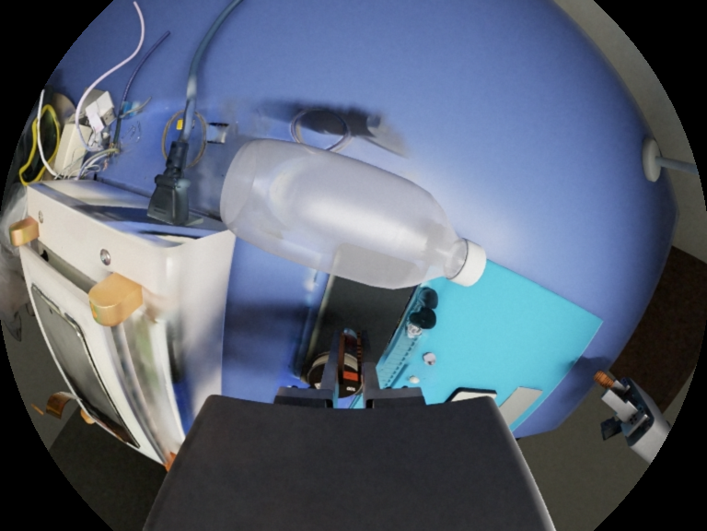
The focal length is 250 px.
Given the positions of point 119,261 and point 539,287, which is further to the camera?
point 539,287

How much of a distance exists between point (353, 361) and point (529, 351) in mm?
215

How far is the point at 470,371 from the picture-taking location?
233 mm

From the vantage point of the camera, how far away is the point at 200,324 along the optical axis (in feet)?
0.440

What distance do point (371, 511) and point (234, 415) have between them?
0.064 metres

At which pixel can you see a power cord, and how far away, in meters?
[164,206], 0.106 meters

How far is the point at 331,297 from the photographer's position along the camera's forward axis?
0.619ft

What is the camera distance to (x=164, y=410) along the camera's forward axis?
0.121 metres

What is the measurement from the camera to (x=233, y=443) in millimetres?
66

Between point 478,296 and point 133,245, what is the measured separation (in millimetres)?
239

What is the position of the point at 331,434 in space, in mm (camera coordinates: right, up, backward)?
(-8, -62, -76)

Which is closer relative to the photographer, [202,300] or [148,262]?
[148,262]

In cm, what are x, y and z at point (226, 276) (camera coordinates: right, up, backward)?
(-9.4, -0.8, -16.7)

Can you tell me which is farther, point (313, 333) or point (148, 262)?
point (313, 333)

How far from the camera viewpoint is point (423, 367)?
0.223m

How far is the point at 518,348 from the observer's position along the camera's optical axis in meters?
0.226

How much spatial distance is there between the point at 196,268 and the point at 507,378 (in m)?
0.339

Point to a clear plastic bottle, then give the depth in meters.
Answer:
(367, 208), 0.111 meters

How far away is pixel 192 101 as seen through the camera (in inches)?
3.96
